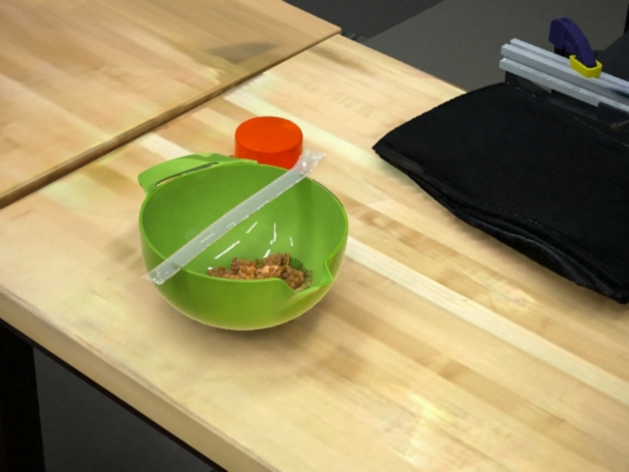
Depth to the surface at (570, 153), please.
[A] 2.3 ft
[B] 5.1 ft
B
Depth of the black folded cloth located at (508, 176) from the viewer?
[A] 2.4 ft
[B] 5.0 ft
B
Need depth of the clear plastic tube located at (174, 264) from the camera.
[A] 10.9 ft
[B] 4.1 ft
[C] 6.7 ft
B
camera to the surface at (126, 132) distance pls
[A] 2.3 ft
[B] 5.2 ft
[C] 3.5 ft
B
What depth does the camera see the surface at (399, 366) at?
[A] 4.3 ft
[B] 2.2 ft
A
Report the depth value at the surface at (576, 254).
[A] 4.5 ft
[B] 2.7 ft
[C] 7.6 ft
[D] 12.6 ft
A
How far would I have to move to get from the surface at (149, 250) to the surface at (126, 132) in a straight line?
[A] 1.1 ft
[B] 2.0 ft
A
